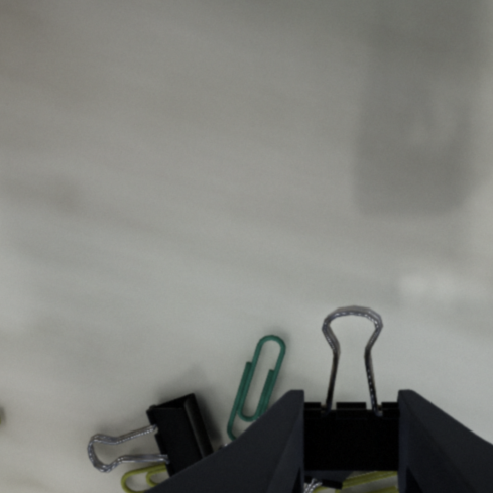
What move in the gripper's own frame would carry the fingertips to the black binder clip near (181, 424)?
4.1 cm left, 2.2 cm down and 2.9 cm forward.

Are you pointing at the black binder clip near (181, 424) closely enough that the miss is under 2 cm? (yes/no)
No.

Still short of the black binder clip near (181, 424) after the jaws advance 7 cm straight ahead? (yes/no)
No.

